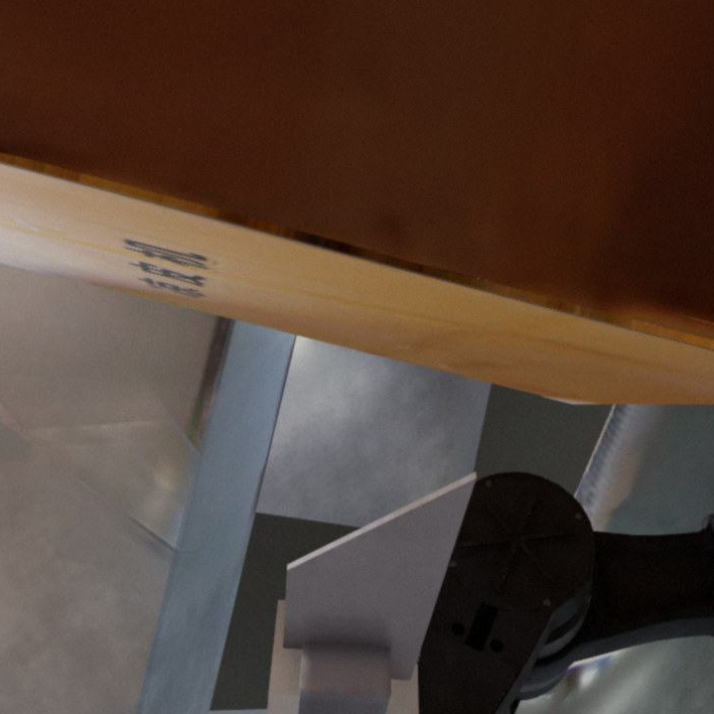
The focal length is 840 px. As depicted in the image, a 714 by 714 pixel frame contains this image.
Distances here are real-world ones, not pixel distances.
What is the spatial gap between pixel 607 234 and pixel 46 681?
1030 mm

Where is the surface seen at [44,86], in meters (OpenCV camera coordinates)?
(-0.192, -0.166, 0.513)

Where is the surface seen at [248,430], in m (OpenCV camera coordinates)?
(-0.188, 0.128, 1.459)

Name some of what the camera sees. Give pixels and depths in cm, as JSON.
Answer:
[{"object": "utility knife", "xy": [351, 632], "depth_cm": 8.3}]

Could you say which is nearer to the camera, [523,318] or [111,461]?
[523,318]

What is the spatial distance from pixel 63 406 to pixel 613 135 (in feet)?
3.05

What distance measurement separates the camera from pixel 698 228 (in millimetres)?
592

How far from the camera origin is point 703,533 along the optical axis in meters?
0.46

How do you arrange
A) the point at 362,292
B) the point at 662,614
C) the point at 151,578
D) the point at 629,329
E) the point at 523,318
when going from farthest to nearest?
the point at 151,578, the point at 362,292, the point at 523,318, the point at 629,329, the point at 662,614

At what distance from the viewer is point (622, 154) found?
1.914 feet

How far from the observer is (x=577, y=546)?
39.8cm

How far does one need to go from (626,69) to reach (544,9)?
71 mm

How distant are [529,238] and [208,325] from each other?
75.6 centimetres

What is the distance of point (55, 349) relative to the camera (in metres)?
1.25

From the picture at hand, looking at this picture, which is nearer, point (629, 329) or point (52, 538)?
point (629, 329)

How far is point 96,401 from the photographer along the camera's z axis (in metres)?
1.24

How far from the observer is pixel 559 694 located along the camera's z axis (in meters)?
1.28

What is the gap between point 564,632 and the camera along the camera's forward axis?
41.8 cm
